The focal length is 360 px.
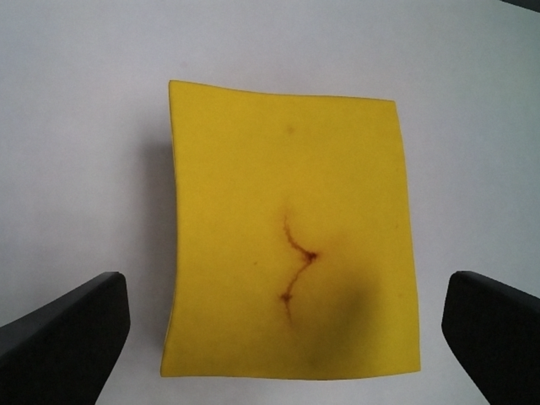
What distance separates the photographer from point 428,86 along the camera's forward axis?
25.0cm

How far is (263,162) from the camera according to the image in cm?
14.7

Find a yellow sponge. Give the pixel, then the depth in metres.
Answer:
[274,290], 0.138 metres

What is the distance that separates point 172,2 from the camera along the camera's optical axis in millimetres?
218

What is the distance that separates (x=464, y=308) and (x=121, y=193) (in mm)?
163

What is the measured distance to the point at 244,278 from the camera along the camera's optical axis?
0.136m

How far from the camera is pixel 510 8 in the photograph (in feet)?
0.924

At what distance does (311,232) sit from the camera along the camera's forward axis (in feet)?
0.477

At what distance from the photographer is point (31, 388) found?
0.211 feet

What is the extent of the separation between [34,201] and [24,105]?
2.10 inches

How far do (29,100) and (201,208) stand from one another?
129 mm

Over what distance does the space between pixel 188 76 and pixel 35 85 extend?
8.3 centimetres

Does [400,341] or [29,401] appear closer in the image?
[29,401]

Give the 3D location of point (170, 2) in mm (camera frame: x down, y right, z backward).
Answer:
(-123, -61, -218)

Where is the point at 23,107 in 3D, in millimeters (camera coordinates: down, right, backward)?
(-51, -132, -186)

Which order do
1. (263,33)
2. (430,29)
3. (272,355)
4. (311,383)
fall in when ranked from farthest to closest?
(430,29)
(263,33)
(311,383)
(272,355)

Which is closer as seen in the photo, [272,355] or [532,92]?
[272,355]

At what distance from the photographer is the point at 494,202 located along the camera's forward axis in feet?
0.799
